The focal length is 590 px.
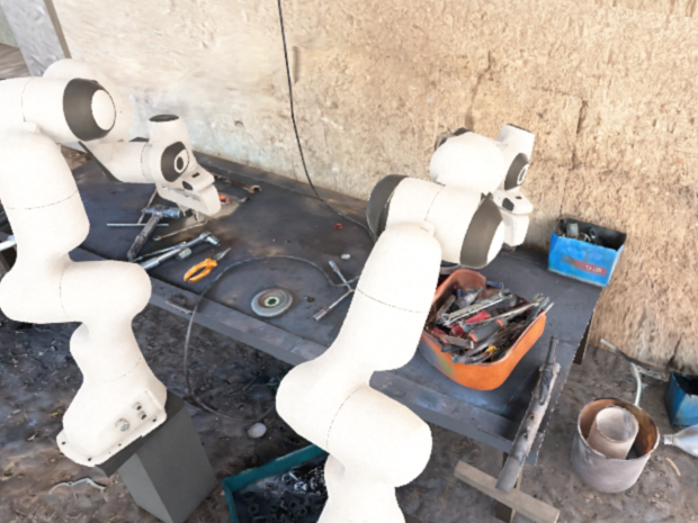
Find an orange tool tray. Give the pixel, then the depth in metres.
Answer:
(477, 371), 1.286 metres

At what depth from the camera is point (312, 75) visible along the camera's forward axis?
1894 mm

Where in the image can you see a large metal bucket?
(594, 471)

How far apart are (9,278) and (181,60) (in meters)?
1.317

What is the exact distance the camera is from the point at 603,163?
4.861 ft

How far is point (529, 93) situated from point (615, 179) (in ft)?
1.062

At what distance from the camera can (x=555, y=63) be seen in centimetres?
141.7

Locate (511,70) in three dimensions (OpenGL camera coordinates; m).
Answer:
(0.429, 0.504, -1.494)

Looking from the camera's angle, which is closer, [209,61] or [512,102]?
[512,102]

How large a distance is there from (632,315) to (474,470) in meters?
0.852

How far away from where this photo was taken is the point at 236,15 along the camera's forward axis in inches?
76.58

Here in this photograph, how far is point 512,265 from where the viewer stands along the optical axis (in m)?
1.666

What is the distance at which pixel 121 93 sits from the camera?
122.7 cm

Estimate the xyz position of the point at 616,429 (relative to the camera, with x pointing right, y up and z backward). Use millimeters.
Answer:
(727, -457, -1515)

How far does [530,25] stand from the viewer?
4.606ft

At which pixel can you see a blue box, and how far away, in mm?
(581, 264), 1555 mm

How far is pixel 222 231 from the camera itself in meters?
1.921

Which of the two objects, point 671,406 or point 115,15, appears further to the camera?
point 115,15

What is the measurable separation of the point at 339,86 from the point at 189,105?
2.426ft

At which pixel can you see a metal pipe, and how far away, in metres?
(542,395), 1.123 metres

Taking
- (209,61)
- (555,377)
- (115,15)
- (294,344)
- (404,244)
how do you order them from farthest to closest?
(115,15), (209,61), (294,344), (555,377), (404,244)
